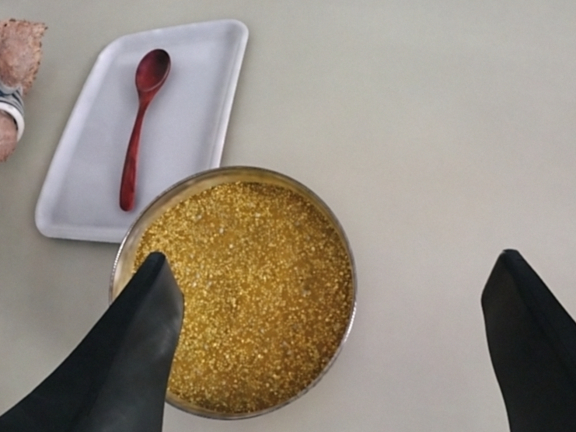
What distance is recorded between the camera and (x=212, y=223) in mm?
244

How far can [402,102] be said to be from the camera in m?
0.33

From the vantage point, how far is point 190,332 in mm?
219

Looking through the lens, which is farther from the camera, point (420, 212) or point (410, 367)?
point (420, 212)

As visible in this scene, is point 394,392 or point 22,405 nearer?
point 22,405

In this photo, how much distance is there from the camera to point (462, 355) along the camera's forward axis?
0.24 m

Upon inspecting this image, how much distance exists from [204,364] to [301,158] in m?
0.18

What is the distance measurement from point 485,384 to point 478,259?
0.301ft

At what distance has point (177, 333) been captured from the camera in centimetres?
10.6

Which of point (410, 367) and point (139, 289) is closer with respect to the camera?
point (139, 289)

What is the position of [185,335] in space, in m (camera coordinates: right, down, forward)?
(-0.061, 0.070, 0.219)

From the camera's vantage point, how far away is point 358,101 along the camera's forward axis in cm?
33.4

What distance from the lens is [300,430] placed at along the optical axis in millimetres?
239

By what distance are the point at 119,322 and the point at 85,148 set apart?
0.35 metres

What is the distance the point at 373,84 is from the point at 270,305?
22.8 centimetres

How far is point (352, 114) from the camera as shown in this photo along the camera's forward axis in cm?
32.9

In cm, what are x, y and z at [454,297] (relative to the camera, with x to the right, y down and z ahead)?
(11.6, 6.0, 25.5)
